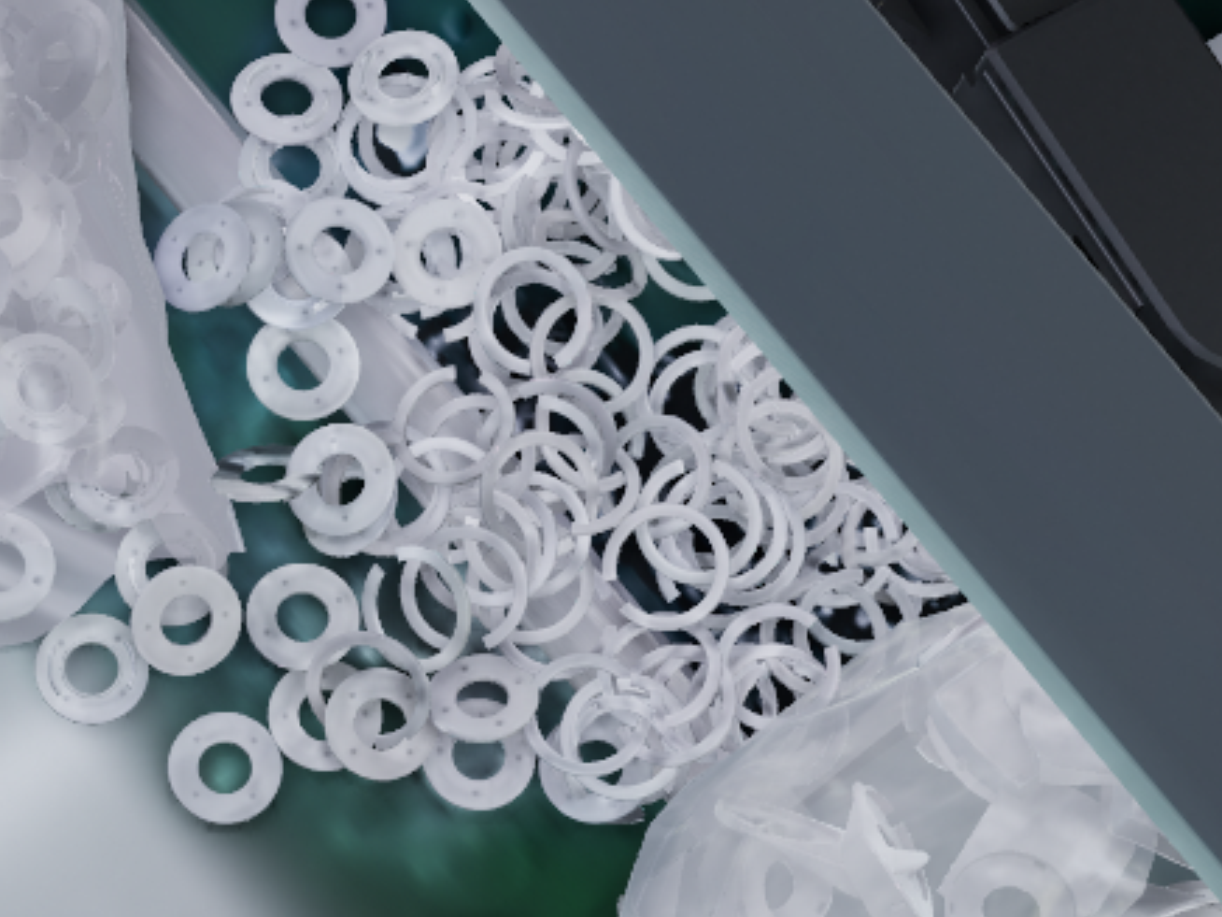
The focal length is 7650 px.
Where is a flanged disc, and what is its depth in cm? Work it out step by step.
Pixel: (63, 696)
Endpoints: (65, 620), (115, 720)
Apparent size = √((115 − 65)² + (720 − 620)²) = 112 px
Real size ≈ 4.6 cm
Depth = focal length × real size ÷ apparent size = 7650 × 4.6 ÷ 112 = 314.2 cm
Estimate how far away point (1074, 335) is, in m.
2.026
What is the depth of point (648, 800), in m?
3.075
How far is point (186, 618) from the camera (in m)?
3.082
